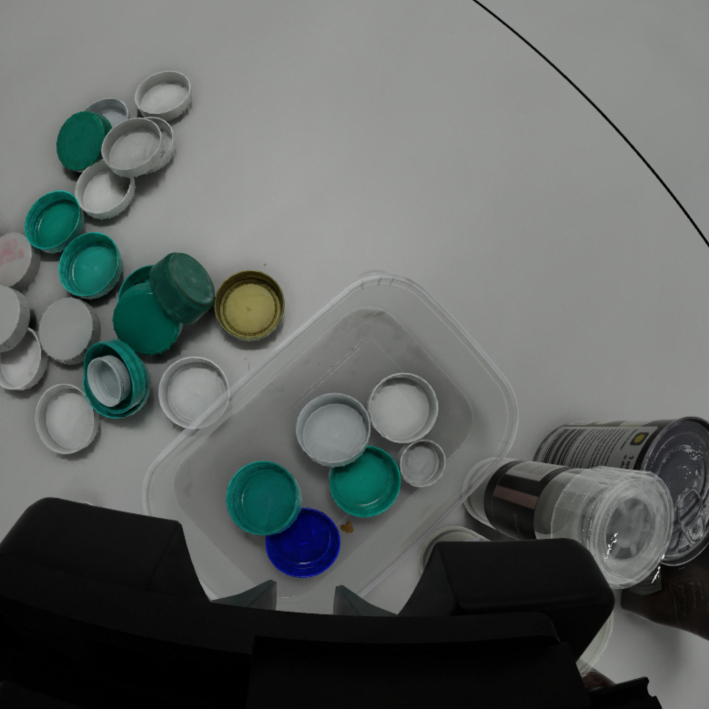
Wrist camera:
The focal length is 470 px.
[request] What is the distance between the gold cap at column 253, row 295 and the white cap at column 56, row 418, measured point to point? Tell me briefly.
[reply] Straight line: 143 millimetres.
[request] Which has the larger distance to the camera, the white cap at column 56, row 418 or the point at column 653, row 170? Answer in a sentence.
[reply] The point at column 653, row 170 sits farther back.
[request] What's the range from the camera to the gold cap at column 253, row 295? Answer in a sentence.
[reply] It's about 270 millimetres away.
[request] how far between the point at column 653, row 170 and the teal cap at column 250, row 503
Tell me briefly.
[reply] About 423 millimetres apart.
[request] How far is the dark green cap at column 194, row 287 located from the point at column 295, row 554? Answer in a sentence.
[reply] I'd say 160 millimetres.
